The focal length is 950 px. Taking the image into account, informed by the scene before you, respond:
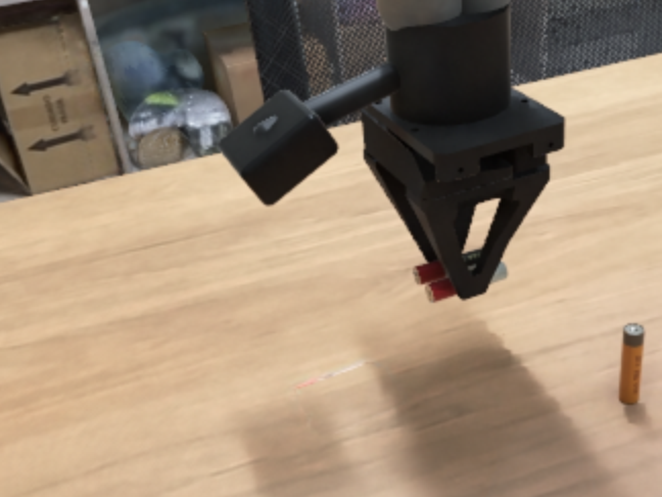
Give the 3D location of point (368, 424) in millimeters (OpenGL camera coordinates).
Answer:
(19, -89, -478)

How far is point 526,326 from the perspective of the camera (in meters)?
0.534

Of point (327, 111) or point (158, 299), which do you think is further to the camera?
point (158, 299)

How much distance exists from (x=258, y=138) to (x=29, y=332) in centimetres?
24.7

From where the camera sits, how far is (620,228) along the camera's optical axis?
2.012 feet

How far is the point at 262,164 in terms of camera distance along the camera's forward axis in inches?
15.87

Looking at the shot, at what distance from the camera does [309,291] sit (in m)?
0.588

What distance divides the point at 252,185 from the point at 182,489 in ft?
0.504

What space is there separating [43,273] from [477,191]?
1.105ft

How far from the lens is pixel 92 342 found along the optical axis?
566mm

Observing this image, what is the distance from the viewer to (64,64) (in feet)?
7.174

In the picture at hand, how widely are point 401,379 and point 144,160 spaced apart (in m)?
1.945

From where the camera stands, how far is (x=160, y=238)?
667 mm

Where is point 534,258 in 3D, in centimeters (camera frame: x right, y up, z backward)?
(12.8, -0.6, -59.3)

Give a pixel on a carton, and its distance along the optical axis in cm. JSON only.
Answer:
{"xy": [58, 115], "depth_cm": 223.4}

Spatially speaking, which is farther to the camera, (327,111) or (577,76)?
(577,76)

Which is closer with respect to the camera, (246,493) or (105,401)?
(246,493)

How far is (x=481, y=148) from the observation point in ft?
1.326
